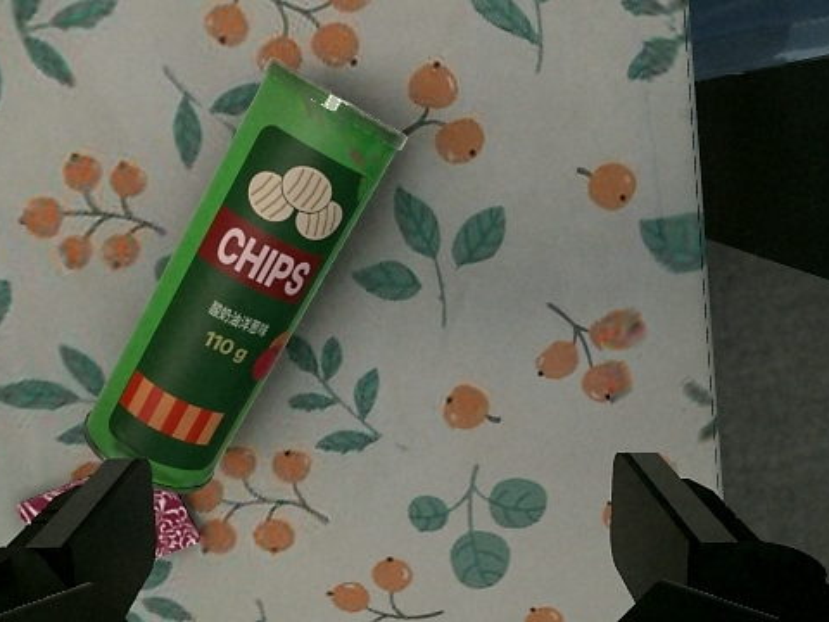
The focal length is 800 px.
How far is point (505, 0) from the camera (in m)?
0.375
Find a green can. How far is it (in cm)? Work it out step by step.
Pixel: (183, 412)
Opposite edges: (171, 259), (295, 329)
Size in pixels = sqrt((295 - 171)^2 + (329 - 259)^2) = 142 px
Physical size ≈ 6.4 cm
Distance = focal length * physical size / size in pixels = 800 * 6.4 / 142 = 36.1 cm
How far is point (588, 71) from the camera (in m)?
0.381
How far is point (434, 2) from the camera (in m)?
0.377
